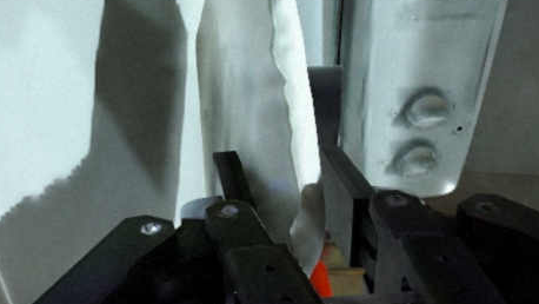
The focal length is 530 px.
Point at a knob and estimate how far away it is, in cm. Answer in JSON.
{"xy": [432, 111], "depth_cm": 63.6}
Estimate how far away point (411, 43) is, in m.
0.602
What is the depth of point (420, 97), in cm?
63.5
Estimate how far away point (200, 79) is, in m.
0.271
